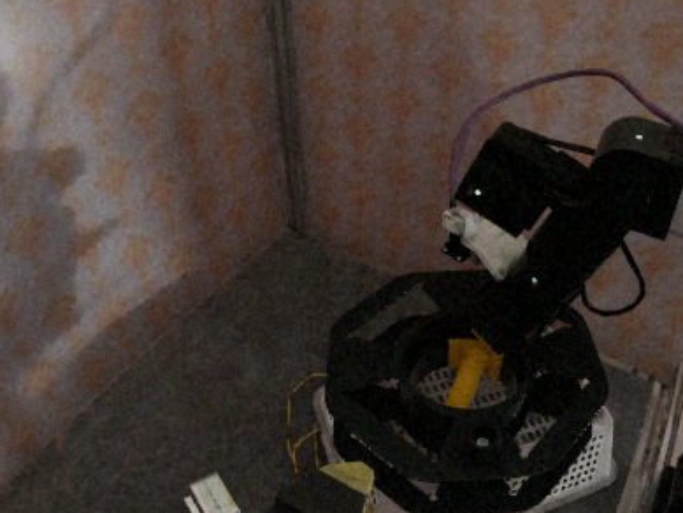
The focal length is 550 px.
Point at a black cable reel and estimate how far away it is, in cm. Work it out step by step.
Position in the image: (411, 354)
Edge pixels: (325, 399), (608, 387)
Size in the image = √((608 − 325)² + (399 − 387)²) = 283 px
True size ≈ 25.6 cm
Depth = focal length × true size / size in the image = 550 × 25.6 / 283 = 49.8 cm
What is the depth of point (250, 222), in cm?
96.1
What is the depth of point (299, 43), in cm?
81.7
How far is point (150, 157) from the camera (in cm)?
69.1
